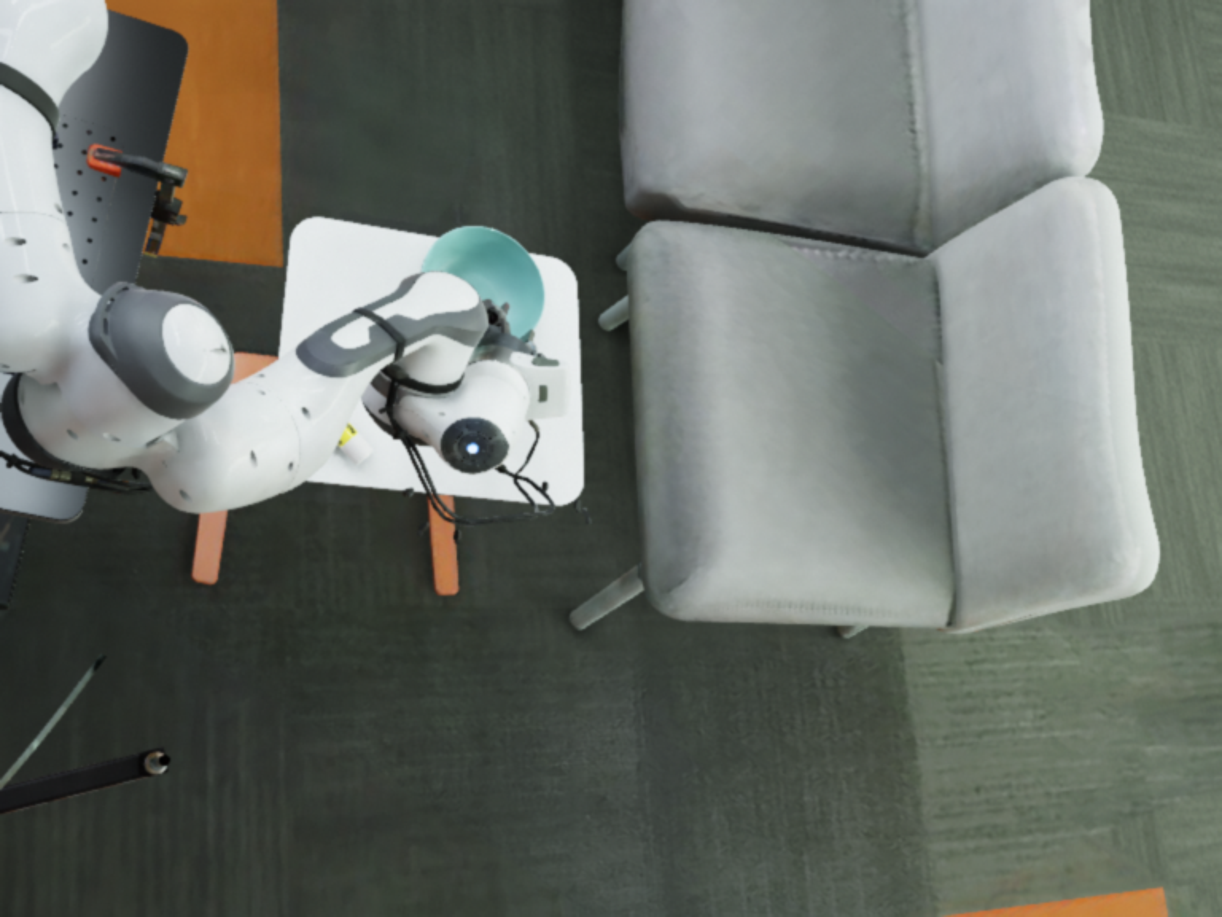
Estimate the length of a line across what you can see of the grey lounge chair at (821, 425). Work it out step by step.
Actual size ≈ 75.9 cm
Endpoints: (635, 446), (1134, 392)
Apparent size = √((1134 - 635)² + (446 - 392)²) = 502 px
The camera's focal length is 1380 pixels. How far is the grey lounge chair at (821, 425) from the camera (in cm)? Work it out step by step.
Distance = focal length × actual size / apparent size = 1380 × 75.9 / 502 = 208.6 cm
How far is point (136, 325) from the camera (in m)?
1.075
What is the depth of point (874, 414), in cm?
233.1
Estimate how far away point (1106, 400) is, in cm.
206.2
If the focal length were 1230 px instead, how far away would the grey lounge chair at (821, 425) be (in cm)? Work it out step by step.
Distance = focal length × actual size / apparent size = 1230 × 75.9 / 502 = 186.0 cm
